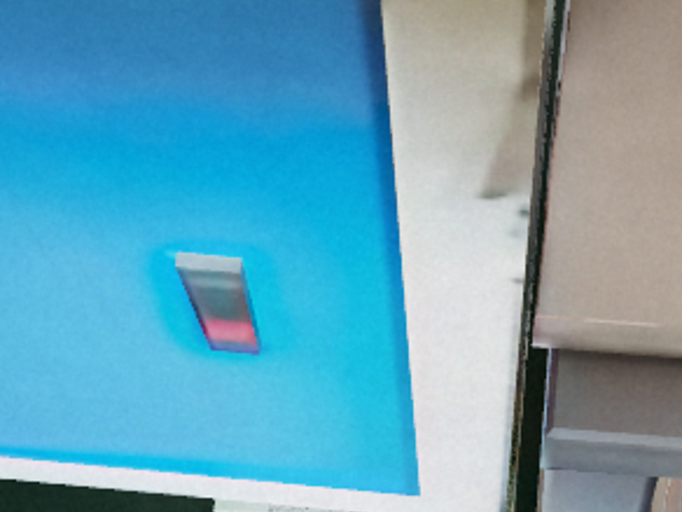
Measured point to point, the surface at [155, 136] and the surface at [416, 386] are 21.2 cm apart.
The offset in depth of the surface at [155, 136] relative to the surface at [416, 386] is -17.4 cm.
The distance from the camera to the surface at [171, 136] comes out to 51.0 cm.
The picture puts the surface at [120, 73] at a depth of 48.0 cm.
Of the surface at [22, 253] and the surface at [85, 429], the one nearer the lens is the surface at [22, 253].
